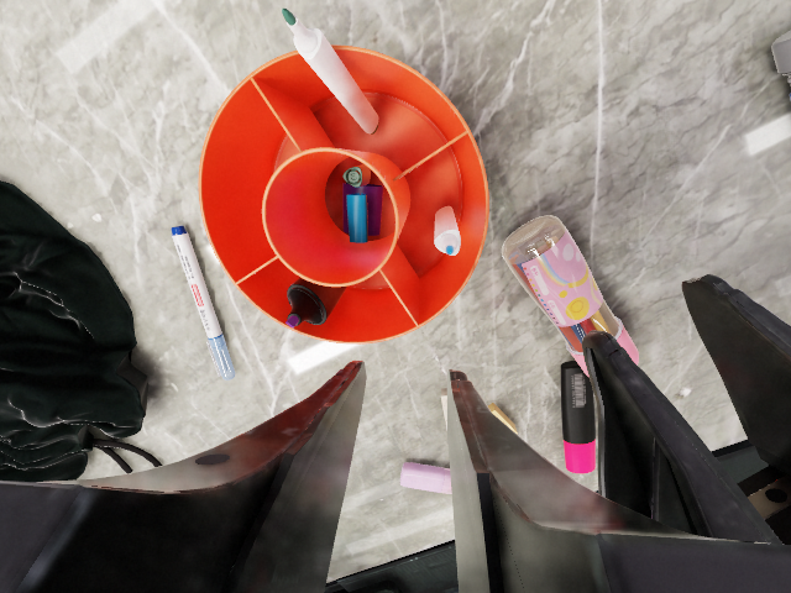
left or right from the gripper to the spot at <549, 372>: Right
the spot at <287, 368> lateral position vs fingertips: Left: 11.4 cm
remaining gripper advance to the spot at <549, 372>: 10.4 cm
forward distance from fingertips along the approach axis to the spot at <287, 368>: 10.3 cm
